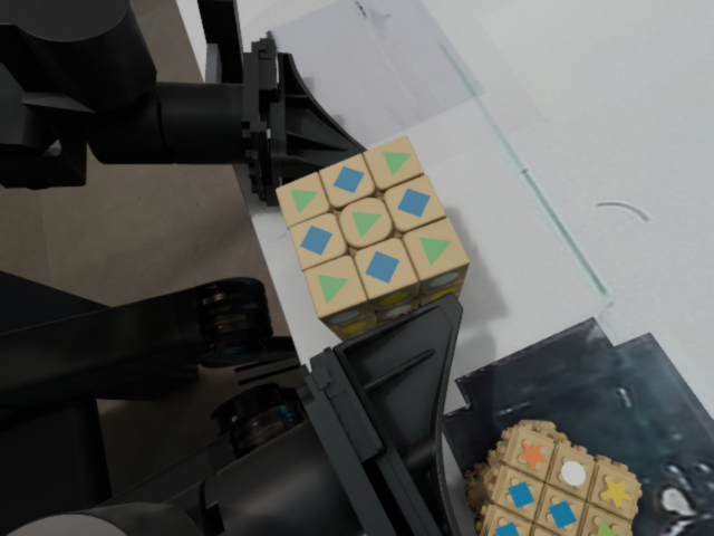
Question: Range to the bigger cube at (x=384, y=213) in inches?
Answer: 9.5

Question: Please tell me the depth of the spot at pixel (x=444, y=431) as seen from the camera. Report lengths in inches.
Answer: 11.0

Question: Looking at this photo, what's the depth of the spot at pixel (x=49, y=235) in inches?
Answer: 53.5

